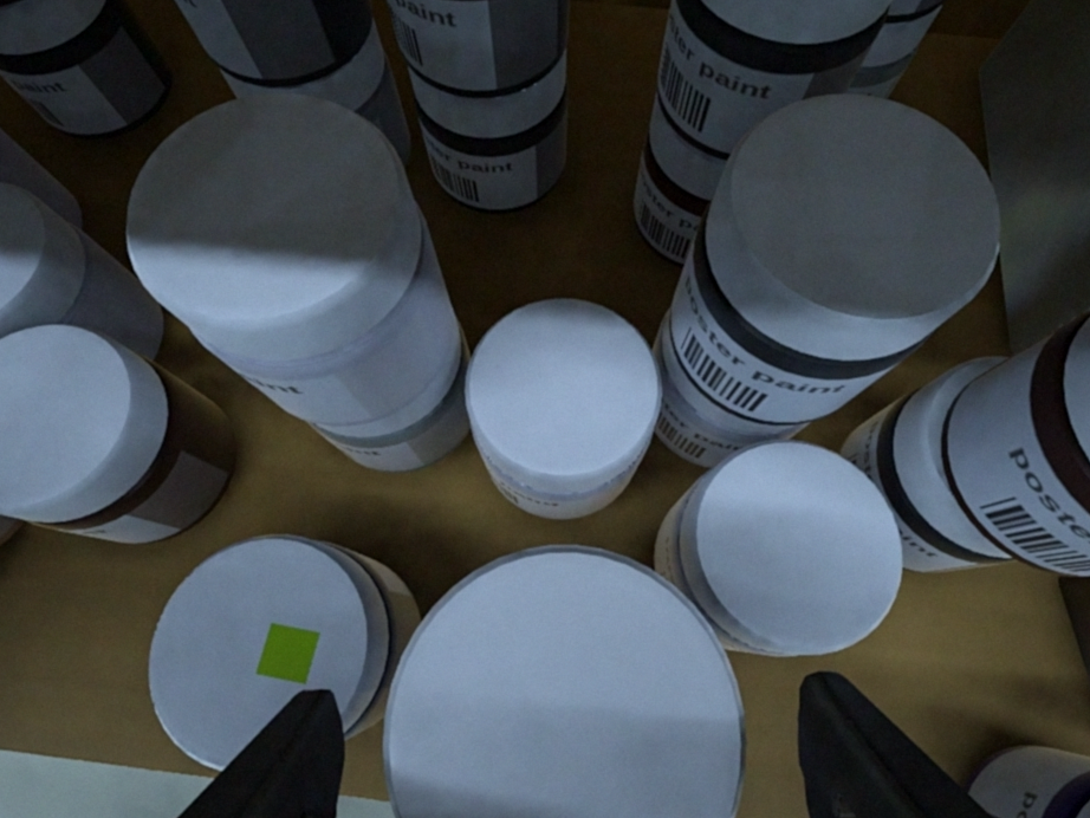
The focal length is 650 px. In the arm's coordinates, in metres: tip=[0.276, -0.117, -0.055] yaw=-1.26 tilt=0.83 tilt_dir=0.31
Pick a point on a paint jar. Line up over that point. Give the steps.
Paint jar: pixel (136, 84)
Spot straight below the gripper: (565, 686)
Gap right in the picture: about -0.144 m
Gap up in the picture: about 0.193 m
Picture right, in the arm's axes = (cos(yaw), sin(yaw)) = (cos(-1.26), sin(-1.26)) = (0.306, -0.952)
Picture up, in the arm's axes = (-sin(yaw), cos(yaw)) = (0.952, 0.306)
Move = gap right * picture right + gap up * picture up = -0.144 * (0.306, -0.952) + 0.193 * (0.952, 0.306) = (0.140, 0.196) m
New position = tip + move = (0.276, -0.117) + (0.140, 0.196) = (0.416, 0.079) m
Length of the move = sqrt(0.140^2 + 0.196^2) = 0.241 m
Lined up before moving (within 0.02 m)? 0.241 >= 0.02, so no
